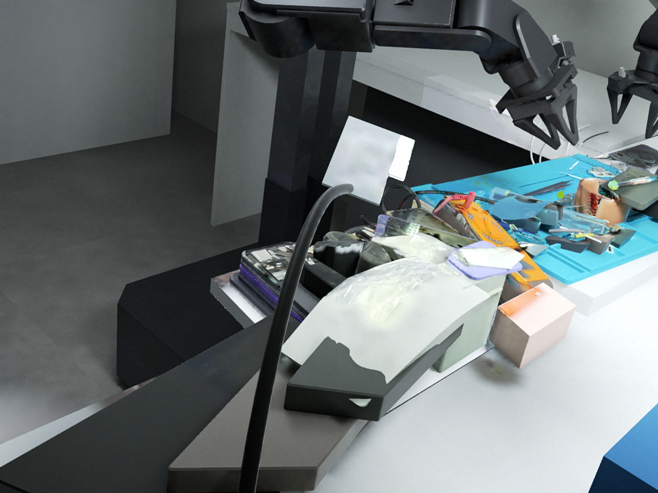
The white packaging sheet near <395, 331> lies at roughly 2.4 ft from the camera.
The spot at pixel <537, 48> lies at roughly 3.3 ft from the camera.
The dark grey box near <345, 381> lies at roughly 2.2 ft from the camera.
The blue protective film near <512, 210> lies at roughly 3.6 ft from the camera.
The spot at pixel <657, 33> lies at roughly 4.4 ft from the camera.
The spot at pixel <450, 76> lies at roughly 6.4 ft from the camera.
